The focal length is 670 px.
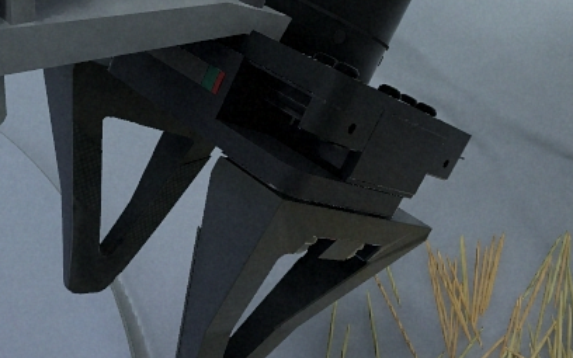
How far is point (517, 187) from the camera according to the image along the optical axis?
424 millimetres

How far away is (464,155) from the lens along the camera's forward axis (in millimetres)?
444

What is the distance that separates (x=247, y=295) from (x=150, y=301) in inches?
7.77

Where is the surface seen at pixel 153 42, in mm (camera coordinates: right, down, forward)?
(-26, -27, 132)

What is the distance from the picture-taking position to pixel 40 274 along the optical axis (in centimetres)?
31.1

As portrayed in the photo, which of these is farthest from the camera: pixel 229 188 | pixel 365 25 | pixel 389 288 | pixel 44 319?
pixel 389 288

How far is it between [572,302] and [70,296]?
0.251 meters

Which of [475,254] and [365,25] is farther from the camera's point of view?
[475,254]

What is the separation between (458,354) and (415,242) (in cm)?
17.0

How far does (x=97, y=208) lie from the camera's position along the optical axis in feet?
0.671

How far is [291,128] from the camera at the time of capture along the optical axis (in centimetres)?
17.6

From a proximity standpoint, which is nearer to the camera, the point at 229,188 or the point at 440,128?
the point at 229,188

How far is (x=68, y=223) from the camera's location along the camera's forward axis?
20.3 cm

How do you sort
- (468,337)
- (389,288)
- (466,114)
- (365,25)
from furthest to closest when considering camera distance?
(466,114), (389,288), (468,337), (365,25)

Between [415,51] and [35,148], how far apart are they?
0.962 feet

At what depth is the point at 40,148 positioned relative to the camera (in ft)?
1.378

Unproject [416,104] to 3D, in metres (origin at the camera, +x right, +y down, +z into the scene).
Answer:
(0.033, -0.019, 0.174)

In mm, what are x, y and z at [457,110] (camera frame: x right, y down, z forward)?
(118, -48, 480)

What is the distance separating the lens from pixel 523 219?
40.3 cm

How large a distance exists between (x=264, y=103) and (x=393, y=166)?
33 mm

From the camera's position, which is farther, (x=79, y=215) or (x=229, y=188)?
(x=79, y=215)

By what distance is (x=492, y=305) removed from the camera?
0.354 m

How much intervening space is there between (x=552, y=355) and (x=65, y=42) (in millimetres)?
287
